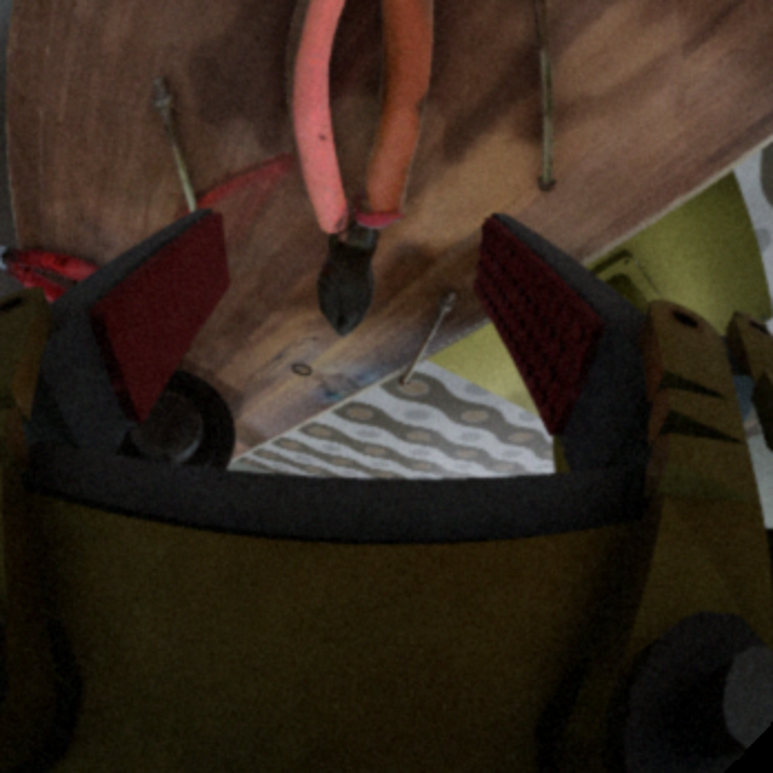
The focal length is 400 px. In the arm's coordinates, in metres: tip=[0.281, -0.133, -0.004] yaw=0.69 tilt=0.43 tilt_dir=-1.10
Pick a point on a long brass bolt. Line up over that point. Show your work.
Long brass bolt: pixel (545, 76)
Where the gripper would land: (372, 126)
Error right in the picture ≈ 0.063 m
Error up in the picture ≈ 0.035 m
Picture right, in the arm's axes = (cos(yaw), sin(yaw)) = (cos(0.69), sin(0.69)) = (0.771, 0.637)
Picture up, in the arm's axes = (-sin(yaw), cos(yaw)) = (-0.637, 0.771)
Move = error right × picture right + error up × picture up = 0.063 × (0.771, 0.637) + 0.035 × (-0.637, 0.771) = (0.026, 0.067) m
New position = tip + move = (0.281, -0.133) + (0.026, 0.067) = (0.307, -0.066) m
Distance to move = √(0.026² + 0.067²) = 0.072 m
Already lined up (within 0.02 m)? 0.072 ≥ 0.02, so no
